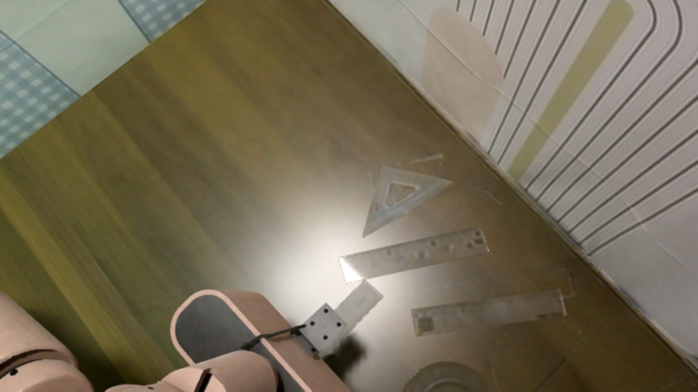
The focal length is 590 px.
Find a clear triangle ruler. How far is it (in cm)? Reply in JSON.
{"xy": [420, 196], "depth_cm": 65.7}
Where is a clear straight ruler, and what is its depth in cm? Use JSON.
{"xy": [539, 305], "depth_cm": 61.9}
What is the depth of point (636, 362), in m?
0.601
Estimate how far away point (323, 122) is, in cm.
69.0
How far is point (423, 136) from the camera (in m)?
0.677
